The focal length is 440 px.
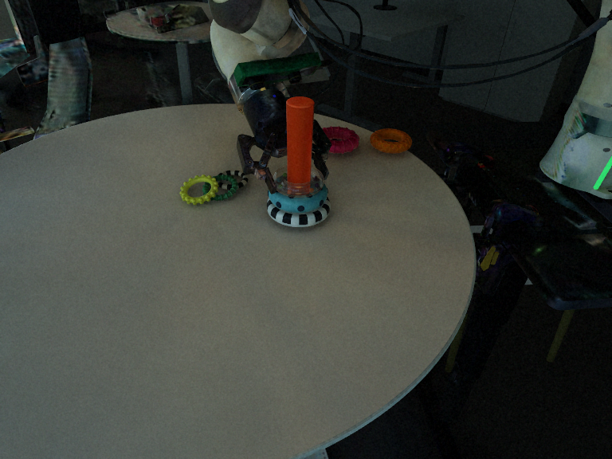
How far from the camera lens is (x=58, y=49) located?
6.278 feet

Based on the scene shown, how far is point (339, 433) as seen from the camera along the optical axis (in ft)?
1.46

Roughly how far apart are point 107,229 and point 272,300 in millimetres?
307

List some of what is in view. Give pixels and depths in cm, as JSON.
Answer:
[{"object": "orange upright post", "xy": [297, 172], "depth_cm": 68.1}, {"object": "yellow green ring", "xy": [202, 201], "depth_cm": 74.8}, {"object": "clear transparent ring", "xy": [289, 190], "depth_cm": 67.6}, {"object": "orange ring", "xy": [398, 146], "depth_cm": 91.2}]

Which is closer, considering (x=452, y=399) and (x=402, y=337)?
(x=402, y=337)

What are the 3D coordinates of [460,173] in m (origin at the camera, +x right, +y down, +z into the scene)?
(0.337, -0.122, 0.962)

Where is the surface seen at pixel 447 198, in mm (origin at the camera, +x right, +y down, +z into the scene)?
(254, -56, 795)

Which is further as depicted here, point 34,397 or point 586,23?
point 586,23

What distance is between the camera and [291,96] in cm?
80.3

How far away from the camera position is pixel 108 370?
0.50m

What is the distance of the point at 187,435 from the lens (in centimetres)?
43.9

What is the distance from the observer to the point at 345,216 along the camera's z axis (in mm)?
742

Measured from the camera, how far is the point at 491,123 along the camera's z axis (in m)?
1.17

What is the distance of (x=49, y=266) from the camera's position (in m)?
0.63

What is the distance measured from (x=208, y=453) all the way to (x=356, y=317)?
23.5 cm

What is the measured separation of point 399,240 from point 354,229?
74 millimetres

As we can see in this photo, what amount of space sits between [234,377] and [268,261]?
196 mm

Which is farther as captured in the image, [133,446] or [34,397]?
[34,397]
